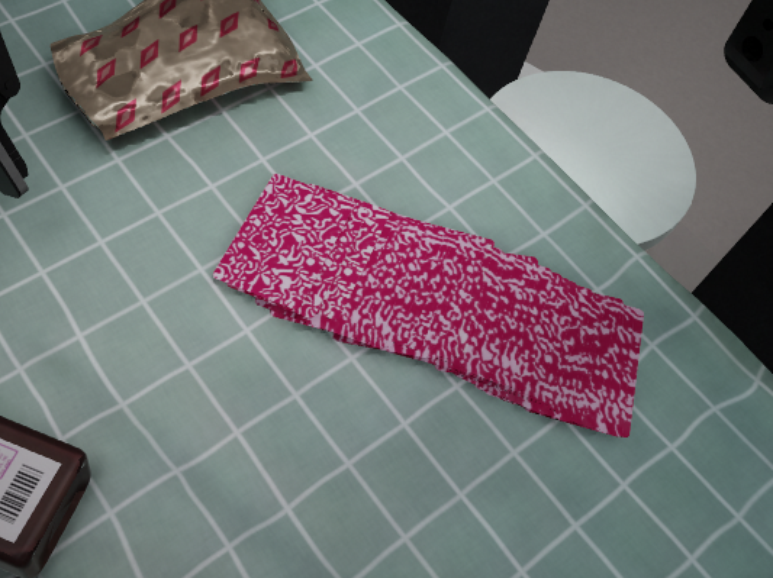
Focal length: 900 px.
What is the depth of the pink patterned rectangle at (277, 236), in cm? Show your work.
Actual size ≈ 5.6 cm
Endpoints: (245, 219), (324, 261)
Apparent size = √((324 - 245)² + (261 - 219)²) = 89 px
Depth = focal length · actual size / apparent size = 900 · 5.6 / 89 = 56.6 cm
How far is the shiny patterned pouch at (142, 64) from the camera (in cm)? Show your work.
Actual size ≈ 15.1 cm
Endpoints: (62, 88), (281, 24)
Apparent size = √((281 - 62)² + (88 - 24)²) = 228 px
Depth = focal length · actual size / apparent size = 900 · 15.1 / 228 = 59.6 cm
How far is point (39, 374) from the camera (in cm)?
48.7
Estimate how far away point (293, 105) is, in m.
0.601
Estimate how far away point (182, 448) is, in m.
0.473
